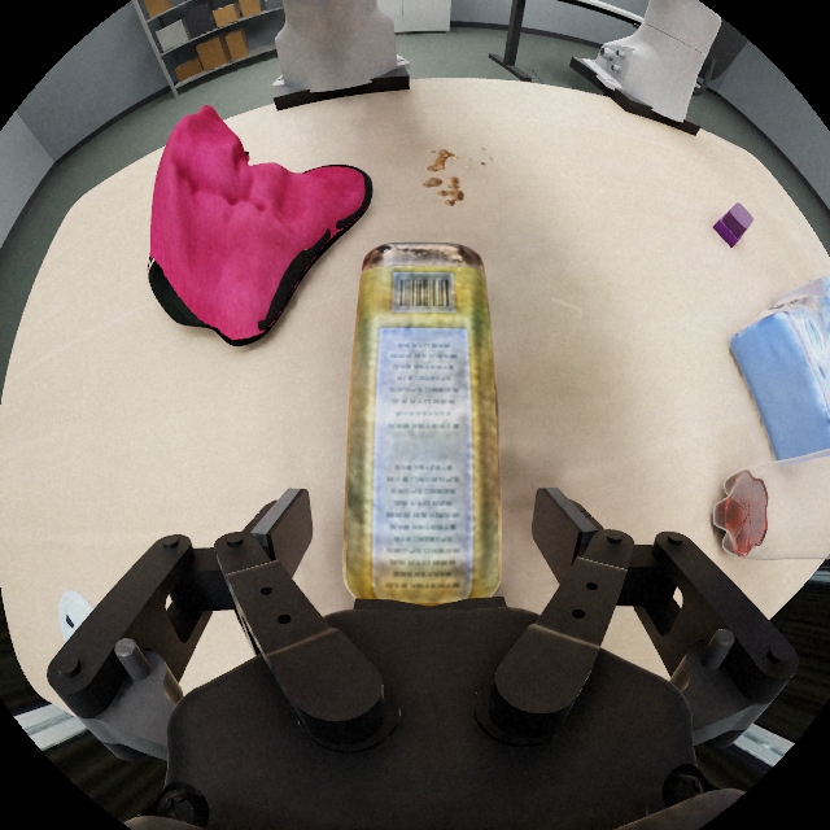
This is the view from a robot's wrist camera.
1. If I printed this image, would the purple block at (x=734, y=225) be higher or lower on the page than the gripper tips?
In the image, the purple block at (x=734, y=225) appears higher than the gripper tips.
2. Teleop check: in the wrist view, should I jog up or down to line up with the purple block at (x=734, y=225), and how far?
Looks like 217 millimetres up.
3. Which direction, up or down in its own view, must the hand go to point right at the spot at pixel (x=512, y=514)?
It has to go down to point at the spot at pixel (x=512, y=514).
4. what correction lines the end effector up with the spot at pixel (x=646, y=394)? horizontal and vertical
About 147 millimetres to the right and 36 millimetres up.
